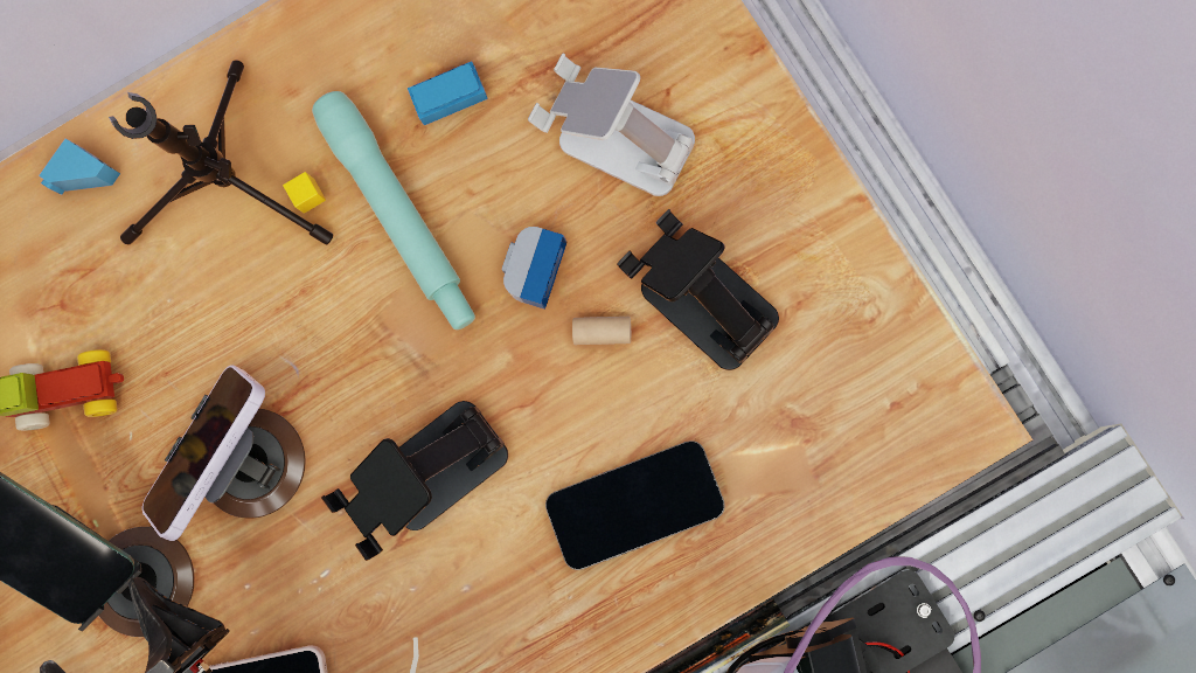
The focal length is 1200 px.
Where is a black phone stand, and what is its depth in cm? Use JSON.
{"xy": [475, 450], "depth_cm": 104.9}
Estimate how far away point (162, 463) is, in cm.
107.8
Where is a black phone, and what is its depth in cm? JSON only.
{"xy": [44, 550], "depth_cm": 95.7}
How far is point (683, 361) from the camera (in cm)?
105.1
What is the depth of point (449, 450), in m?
1.009
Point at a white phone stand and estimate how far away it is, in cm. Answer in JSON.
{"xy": [604, 123], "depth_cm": 98.5}
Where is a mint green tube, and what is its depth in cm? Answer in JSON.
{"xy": [328, 109], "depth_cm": 106.8}
